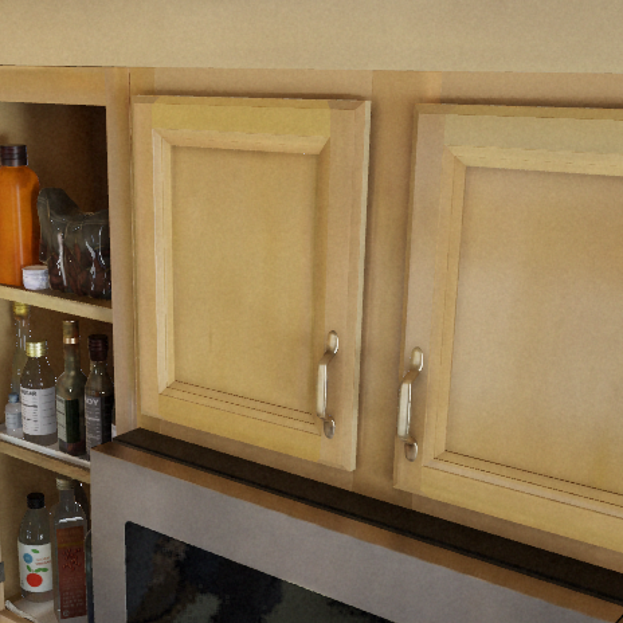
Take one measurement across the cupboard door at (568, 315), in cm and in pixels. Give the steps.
Physical size ≈ 40.6 cm
Endpoints: (556, 534), (580, 107)
Size in the image = √((580 - 556)² + (534 - 107)²) = 428 px
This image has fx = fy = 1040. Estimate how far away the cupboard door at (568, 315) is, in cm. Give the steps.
Depth = focal length · physical size / size in the image = 1040 · 40.6 / 428 = 98.7 cm
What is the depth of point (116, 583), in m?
1.370
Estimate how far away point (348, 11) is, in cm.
105.9
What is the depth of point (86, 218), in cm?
144.8
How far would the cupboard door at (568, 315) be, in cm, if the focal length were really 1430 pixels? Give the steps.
Depth = focal length · physical size / size in the image = 1430 · 40.6 / 428 = 135.6 cm
